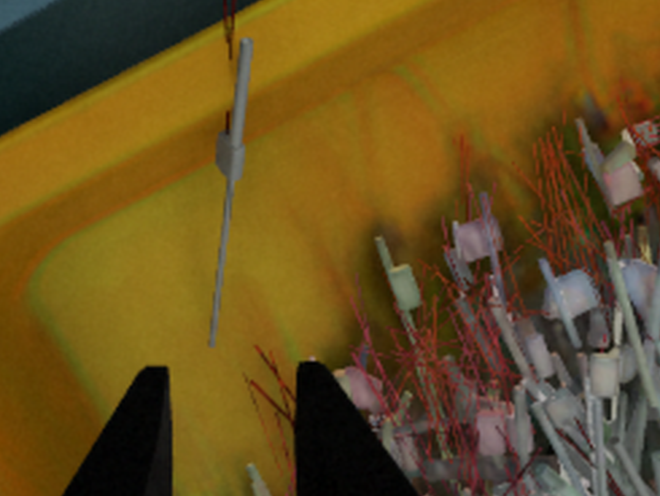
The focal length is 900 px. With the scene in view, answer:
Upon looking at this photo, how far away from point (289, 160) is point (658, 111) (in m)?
0.08

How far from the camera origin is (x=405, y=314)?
18.4 centimetres

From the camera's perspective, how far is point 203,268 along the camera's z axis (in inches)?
7.24

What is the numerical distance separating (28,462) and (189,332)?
0.04 m

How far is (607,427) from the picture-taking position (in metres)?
0.18

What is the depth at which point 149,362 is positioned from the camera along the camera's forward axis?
187 mm

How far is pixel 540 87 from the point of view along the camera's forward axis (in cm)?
18.6

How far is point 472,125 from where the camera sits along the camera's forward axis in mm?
185

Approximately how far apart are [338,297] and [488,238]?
34 millimetres

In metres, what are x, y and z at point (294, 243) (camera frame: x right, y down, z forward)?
(-0.007, -0.001, 0.186)

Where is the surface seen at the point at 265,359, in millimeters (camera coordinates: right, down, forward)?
(-13, 22, 183)

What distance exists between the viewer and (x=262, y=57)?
14.3cm

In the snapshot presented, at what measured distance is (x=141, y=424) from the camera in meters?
0.09

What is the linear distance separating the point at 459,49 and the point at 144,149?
0.07 m

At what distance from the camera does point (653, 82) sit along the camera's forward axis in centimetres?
18.9

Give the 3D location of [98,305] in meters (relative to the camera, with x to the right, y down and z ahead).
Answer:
(-0.047, 0.012, 0.182)
